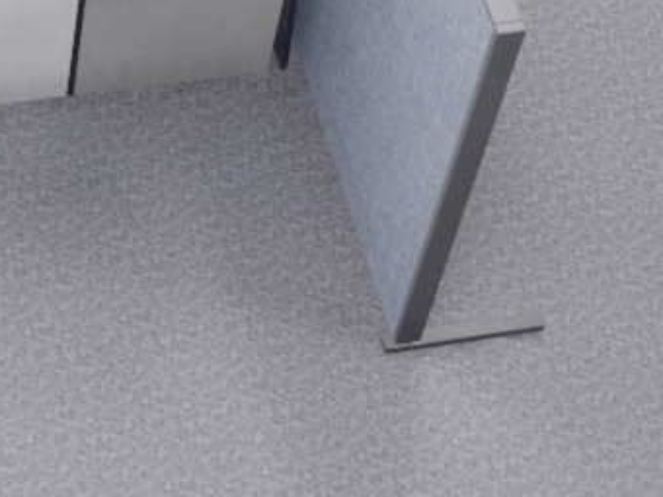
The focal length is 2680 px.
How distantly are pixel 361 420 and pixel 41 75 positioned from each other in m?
0.816

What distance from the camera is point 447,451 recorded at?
434.3cm

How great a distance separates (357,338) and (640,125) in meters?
0.715

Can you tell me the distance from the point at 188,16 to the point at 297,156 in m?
0.314

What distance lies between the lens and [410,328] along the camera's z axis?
4390 mm

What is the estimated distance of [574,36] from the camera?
4884 millimetres

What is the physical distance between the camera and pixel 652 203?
184.80 inches

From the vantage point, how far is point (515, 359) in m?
4.465

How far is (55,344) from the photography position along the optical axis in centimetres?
434.0

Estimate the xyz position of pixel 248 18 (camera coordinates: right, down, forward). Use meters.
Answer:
(-0.142, -0.394, 4.583)

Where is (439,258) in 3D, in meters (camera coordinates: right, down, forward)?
(0.170, 0.015, 4.228)

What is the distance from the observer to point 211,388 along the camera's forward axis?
433.9 cm

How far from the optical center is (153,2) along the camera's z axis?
447.4 cm

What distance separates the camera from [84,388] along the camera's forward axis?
14.111 feet

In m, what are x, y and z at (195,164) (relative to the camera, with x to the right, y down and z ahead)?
(-0.232, -0.144, 4.587)
